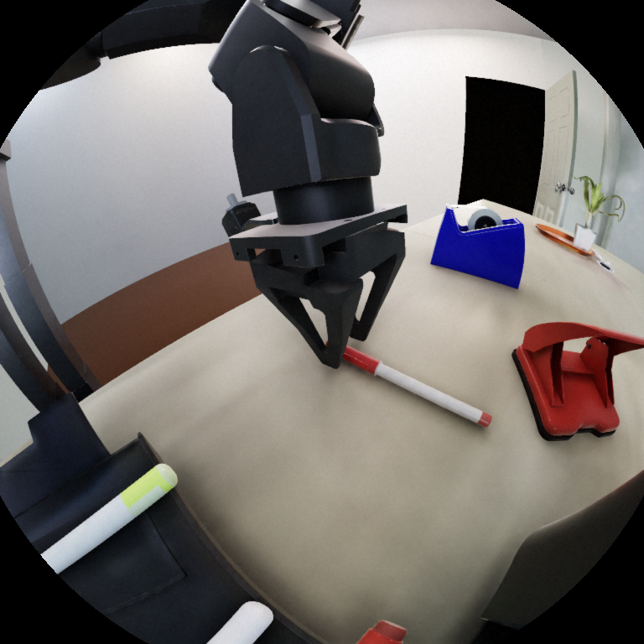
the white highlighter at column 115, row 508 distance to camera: 59 millimeters
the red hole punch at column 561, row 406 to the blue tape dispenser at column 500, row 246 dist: 229 millimeters
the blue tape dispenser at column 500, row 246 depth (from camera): 266 millimeters
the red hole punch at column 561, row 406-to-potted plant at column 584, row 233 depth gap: 362 millimeters
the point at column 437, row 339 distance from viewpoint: 206 millimeters
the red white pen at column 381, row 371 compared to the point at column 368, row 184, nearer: the point at column 368, row 184
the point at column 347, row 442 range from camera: 136 millimeters
